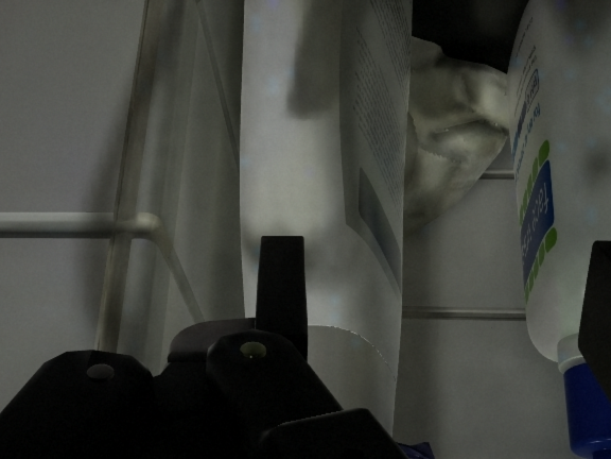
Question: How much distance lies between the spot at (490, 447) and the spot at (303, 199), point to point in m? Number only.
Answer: 0.235

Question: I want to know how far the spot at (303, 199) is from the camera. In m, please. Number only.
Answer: 0.223

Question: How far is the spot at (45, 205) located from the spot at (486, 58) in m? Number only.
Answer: 0.284

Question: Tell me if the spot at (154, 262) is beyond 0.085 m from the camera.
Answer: Yes.

